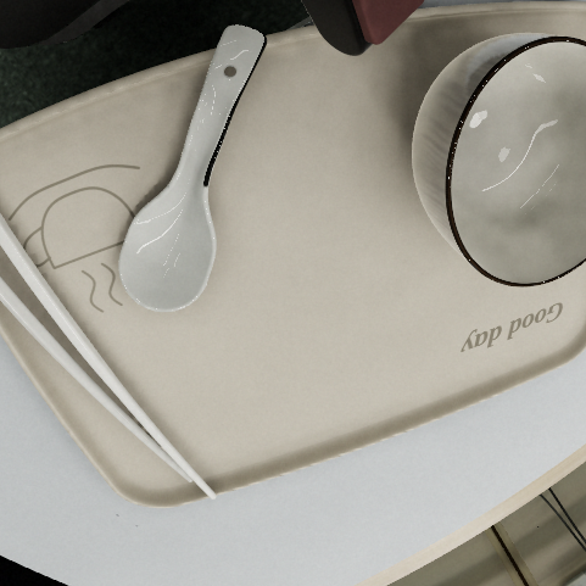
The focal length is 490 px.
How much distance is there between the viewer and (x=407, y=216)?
0.827 ft

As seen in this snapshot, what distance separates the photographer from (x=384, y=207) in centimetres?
24.7

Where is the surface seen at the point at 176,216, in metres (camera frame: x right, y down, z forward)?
(-0.054, -0.036, 0.220)

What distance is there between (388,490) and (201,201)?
0.302m

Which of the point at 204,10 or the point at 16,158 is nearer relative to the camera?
the point at 16,158

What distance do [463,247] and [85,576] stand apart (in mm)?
413

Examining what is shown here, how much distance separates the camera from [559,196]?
0.768ft

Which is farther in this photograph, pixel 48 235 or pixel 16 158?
pixel 48 235

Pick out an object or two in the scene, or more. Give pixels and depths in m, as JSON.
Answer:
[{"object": "white bowl", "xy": [559, 148], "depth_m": 0.228}, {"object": "white soup spoon", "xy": [174, 225], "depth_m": 0.222}]

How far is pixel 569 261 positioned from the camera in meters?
0.215

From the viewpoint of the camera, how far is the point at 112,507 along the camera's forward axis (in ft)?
1.047

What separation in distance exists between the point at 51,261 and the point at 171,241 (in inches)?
2.42

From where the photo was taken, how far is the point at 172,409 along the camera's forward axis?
0.281 m

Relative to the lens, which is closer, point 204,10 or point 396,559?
point 396,559

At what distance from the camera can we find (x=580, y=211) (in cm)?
22.4

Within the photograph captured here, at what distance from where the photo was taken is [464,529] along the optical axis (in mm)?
520

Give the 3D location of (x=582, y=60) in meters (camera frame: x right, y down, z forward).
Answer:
(0.130, -0.107, 0.175)

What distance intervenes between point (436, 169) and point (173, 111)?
0.114 metres
